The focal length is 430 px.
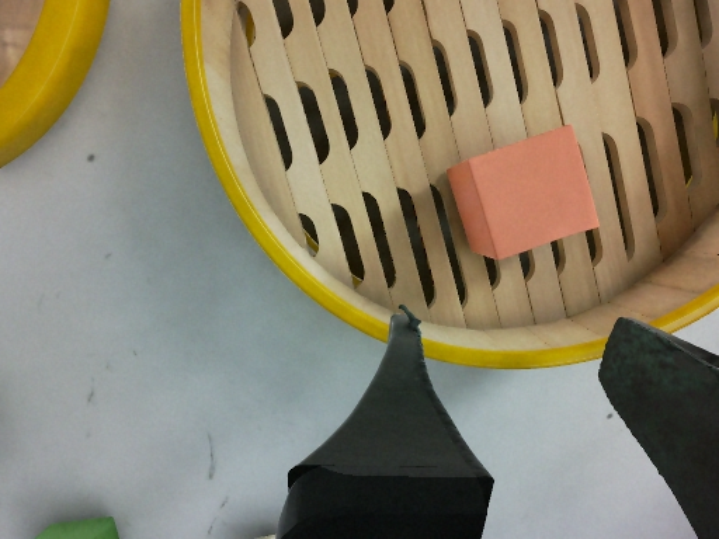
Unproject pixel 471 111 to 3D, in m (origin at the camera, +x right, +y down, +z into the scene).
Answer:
(0.044, -0.062, 0.168)

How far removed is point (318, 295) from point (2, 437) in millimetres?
205

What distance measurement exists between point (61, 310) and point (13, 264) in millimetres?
32

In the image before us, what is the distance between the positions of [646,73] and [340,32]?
4.70 inches

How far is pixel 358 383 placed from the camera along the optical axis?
8.35 inches

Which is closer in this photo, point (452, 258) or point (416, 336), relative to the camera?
point (416, 336)

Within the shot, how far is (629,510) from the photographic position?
217 mm

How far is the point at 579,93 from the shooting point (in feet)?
0.545

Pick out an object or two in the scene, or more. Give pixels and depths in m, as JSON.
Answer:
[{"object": "salmon pink cube", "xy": [493, 191], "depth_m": 0.138}, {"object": "bamboo steamer", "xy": [510, 312], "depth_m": 0.179}]

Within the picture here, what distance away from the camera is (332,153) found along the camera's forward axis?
172 millimetres

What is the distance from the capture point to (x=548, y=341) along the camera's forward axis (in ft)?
0.517

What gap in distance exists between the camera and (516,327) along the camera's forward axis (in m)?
0.179

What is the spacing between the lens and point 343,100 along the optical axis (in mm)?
196

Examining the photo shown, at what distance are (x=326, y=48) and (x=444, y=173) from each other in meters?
0.067

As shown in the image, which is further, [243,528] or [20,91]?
[243,528]

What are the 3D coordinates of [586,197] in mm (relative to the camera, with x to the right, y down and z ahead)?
(73, -23, 138)

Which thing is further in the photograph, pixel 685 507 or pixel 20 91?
pixel 20 91

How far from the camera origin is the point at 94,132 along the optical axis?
0.657 feet
